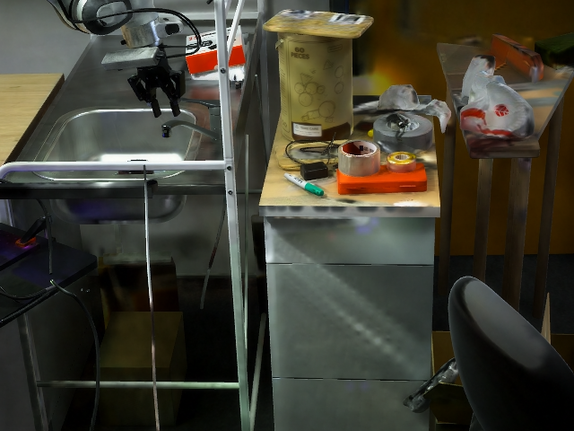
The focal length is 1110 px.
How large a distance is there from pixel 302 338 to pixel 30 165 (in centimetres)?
74.6

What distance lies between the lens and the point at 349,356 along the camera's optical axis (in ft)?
8.615

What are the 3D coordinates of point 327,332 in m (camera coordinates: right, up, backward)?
(0.096, -0.275, -2.600)

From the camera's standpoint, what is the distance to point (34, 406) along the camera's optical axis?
2.844m

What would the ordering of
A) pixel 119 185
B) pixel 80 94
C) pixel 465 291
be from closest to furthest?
pixel 119 185 < pixel 465 291 < pixel 80 94

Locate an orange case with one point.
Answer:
(386, 179)

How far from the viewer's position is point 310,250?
2.502 meters

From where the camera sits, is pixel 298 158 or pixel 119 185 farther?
pixel 298 158

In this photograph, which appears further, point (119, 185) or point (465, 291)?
point (465, 291)

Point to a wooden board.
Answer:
(310, 27)

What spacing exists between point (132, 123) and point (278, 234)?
696 mm

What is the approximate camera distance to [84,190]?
1.783m

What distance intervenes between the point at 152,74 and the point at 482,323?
0.993m

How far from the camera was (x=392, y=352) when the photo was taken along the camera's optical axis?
2611mm

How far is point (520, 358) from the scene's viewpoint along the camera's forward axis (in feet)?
6.044

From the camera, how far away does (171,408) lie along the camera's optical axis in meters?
3.190

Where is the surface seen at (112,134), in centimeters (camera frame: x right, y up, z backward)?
(-47.2, 21.9, -299.7)

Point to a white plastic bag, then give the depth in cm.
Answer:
[482,115], 285.5 cm

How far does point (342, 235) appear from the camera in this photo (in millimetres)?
2477

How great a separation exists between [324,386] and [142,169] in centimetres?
68.3

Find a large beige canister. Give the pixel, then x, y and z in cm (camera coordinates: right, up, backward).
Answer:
(313, 89), at (6.3, 30.0, -264.2)
